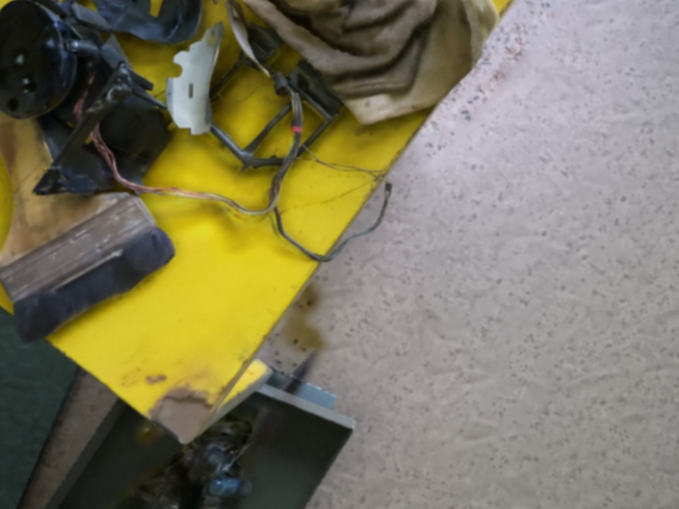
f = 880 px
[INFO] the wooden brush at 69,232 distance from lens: 0.648 m
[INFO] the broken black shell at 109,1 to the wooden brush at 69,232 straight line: 0.179 m
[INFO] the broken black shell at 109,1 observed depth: 0.670 m
